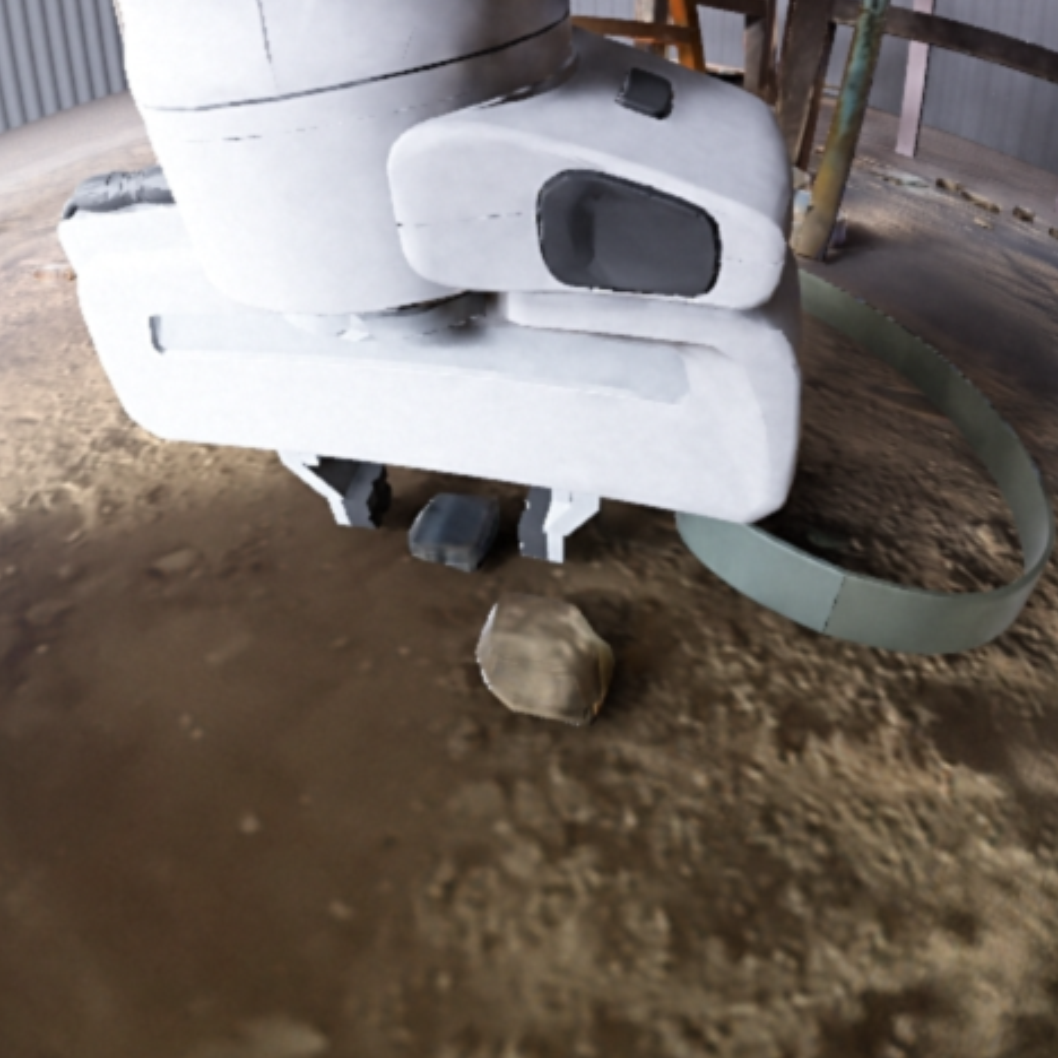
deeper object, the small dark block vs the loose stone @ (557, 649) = The small dark block.
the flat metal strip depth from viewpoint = 21.3 centimeters.
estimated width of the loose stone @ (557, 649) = 3.8 centimeters.
